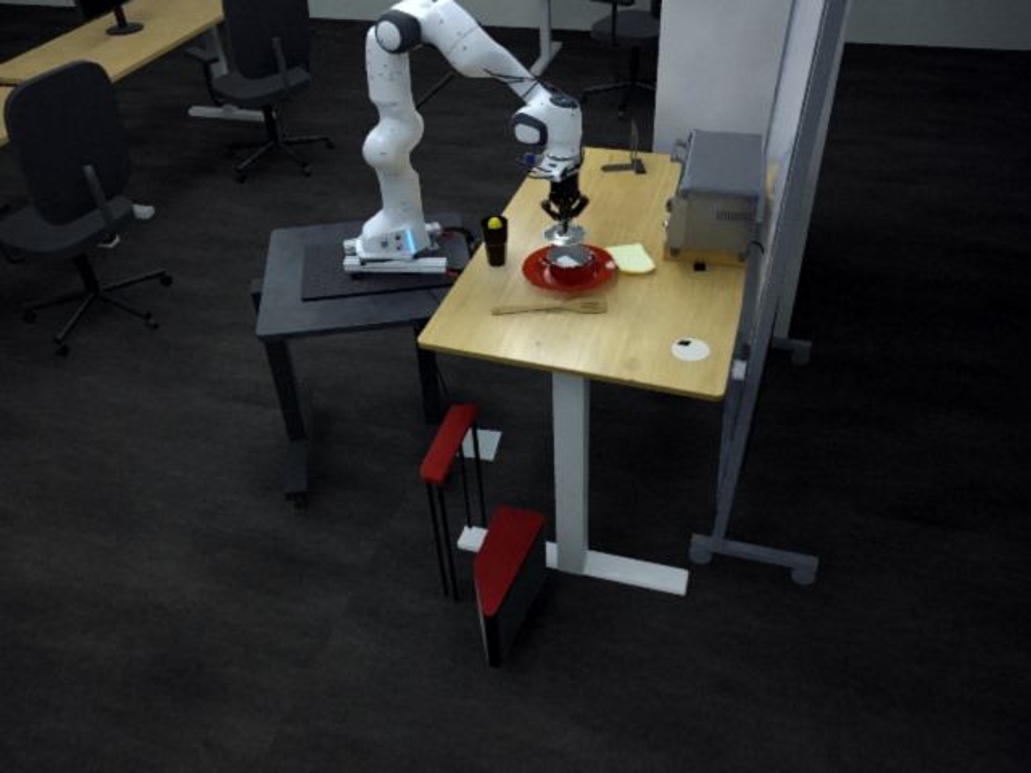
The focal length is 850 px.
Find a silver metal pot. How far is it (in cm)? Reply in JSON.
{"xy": [575, 252], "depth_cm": 236.6}
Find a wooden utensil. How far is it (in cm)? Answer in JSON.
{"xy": [593, 306], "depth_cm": 221.4}
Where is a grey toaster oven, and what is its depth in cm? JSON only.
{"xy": [738, 189], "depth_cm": 216.0}
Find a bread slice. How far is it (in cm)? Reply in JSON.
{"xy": [635, 261], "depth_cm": 234.9}
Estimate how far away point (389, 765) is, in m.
2.153
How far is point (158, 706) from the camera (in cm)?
231.1
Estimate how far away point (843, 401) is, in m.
3.132
